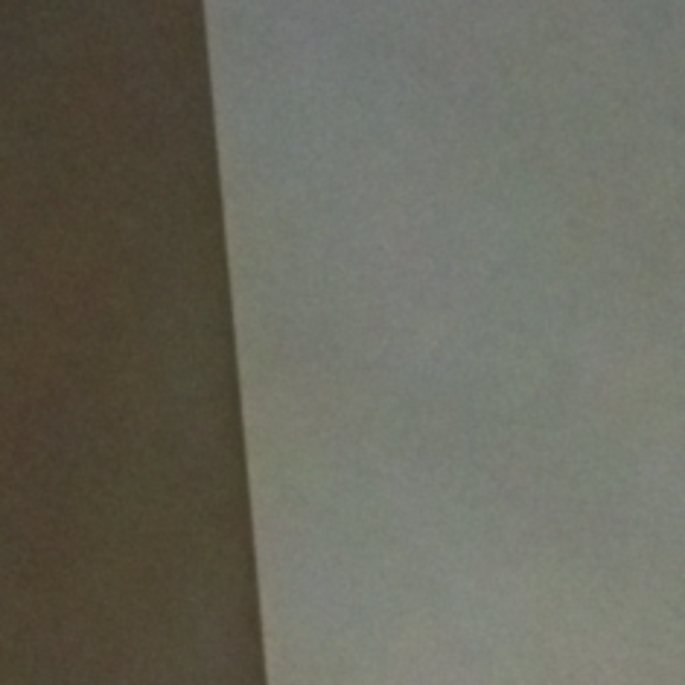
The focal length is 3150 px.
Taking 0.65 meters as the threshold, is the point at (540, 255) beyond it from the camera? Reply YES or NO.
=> YES
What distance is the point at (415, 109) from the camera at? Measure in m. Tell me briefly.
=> Depth: 0.905 meters.
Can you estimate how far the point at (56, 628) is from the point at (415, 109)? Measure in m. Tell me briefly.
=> 0.183 meters or so.
